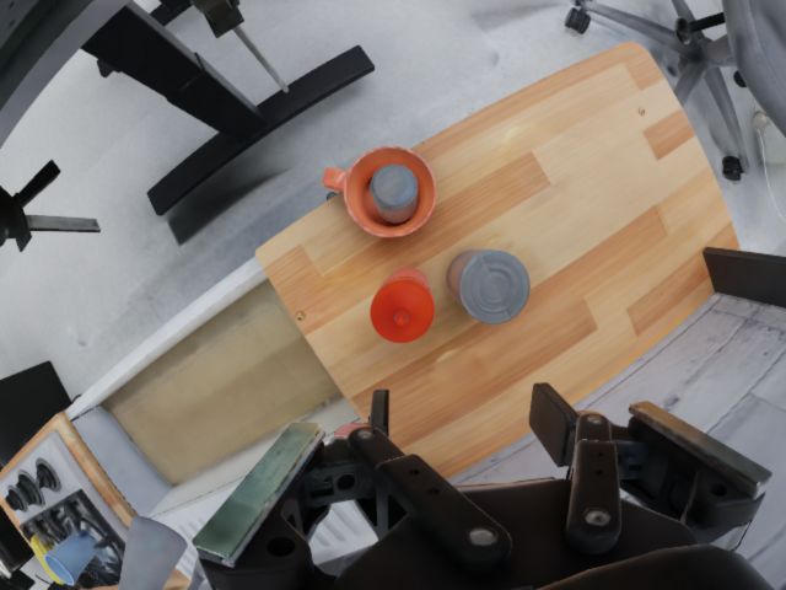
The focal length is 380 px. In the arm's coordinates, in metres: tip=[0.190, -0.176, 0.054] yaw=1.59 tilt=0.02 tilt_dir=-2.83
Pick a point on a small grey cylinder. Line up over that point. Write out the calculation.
Small grey cylinder: at (389, 196)
Going straight down, the gripper lands at: (435, 336)
Offset right in the picture ≈ -0.031 m
Offset up in the picture ≈ 0.098 m
Picture right, in the arm's axes = (cos(yaw), sin(yaw)) = (cos(1.59), sin(1.59)) = (-0.019, 1.000)
Picture up, in the arm's axes = (-sin(yaw), cos(yaw)) = (-1.000, -0.019)
Move = offset right × picture right + offset up × picture up = -0.031 × (-0.019, 1.000) + 0.098 × (-1.000, -0.019) = (-0.097, -0.033) m
Goal = tip + move = (0.190, -0.176) + (-0.097, -0.033) = (0.093, -0.209) m
Distance to move = √((-0.097)² + (-0.033)²) = 0.102 m
Already lined up (within 0.02 m)? 0.102 ≥ 0.02, so no
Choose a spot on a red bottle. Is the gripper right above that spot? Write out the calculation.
Red bottle: at (413, 311)
Going straight down, the gripper lands at: (435, 336)
Offset right in the picture ≈ -0.020 m
Offset up in the picture ≈ 0.037 m
Picture right, in the arm's axes = (cos(yaw), sin(yaw)) = (cos(1.59), sin(1.59)) = (-0.019, 1.000)
Picture up, in the arm's axes = (-sin(yaw), cos(yaw)) = (-1.000, -0.019)
Move = offset right × picture right + offset up × picture up = -0.020 × (-0.019, 1.000) + 0.037 × (-1.000, -0.019) = (-0.037, -0.021) m
Goal = tip + move = (0.190, -0.176) + (-0.037, -0.021) = (0.153, -0.197) m
Distance to move = √((-0.037)² + (-0.021)²) = 0.043 m
Lined up (within 0.02 m)? 0.043 ≥ 0.02, so no
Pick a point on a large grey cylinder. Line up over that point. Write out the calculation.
Large grey cylinder: at (482, 287)
Going straight down, the gripper lands at: (435, 336)
Offset right in the picture ≈ 0.021 m
Offset up in the picture ≈ 0.045 m
Picture right, in the arm's axes = (cos(yaw), sin(yaw)) = (cos(1.59), sin(1.59)) = (-0.019, 1.000)
Picture up, in the arm's axes = (-sin(yaw), cos(yaw)) = (-1.000, -0.019)
Move = offset right × picture right + offset up × picture up = 0.021 × (-0.019, 1.000) + 0.045 × (-1.000, -0.019) = (-0.045, 0.020) m
Goal = tip + move = (0.190, -0.176) + (-0.045, 0.020) = (0.145, -0.156) m
Distance to move = √((-0.045)² + 0.020²) = 0.049 m
Already lined up (within 0.02 m)? 0.049 ≥ 0.02, so no
